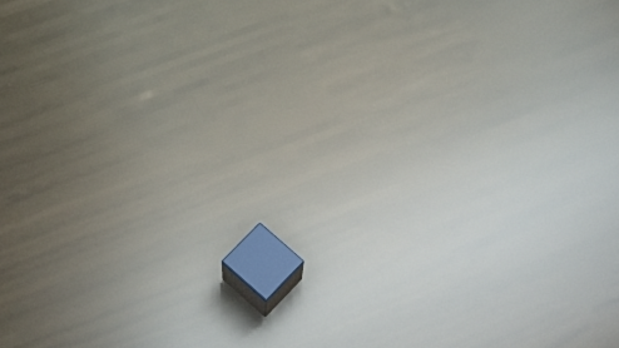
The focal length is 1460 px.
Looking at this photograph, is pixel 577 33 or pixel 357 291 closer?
pixel 357 291

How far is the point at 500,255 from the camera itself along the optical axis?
64.4cm

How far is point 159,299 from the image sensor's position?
0.631m

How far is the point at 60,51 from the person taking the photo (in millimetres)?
671

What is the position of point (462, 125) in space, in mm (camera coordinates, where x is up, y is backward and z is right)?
(22, -666, 70)

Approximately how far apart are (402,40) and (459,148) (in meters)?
0.059

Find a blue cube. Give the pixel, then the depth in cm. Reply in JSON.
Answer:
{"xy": [273, 278], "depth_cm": 60.9}

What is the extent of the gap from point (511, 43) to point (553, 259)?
0.108 meters

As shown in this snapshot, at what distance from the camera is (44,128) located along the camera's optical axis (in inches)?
25.88

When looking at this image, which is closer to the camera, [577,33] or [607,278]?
[607,278]

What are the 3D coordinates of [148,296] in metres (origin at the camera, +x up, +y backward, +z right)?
(-0.053, -0.631, -0.070)

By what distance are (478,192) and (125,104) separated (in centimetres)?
16.4

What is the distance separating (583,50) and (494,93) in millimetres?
49

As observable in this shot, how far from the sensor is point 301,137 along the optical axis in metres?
0.661

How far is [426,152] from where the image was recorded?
66.1 centimetres

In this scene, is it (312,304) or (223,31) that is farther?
(223,31)

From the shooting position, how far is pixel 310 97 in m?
0.668

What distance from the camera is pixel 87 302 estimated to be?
62.9 centimetres
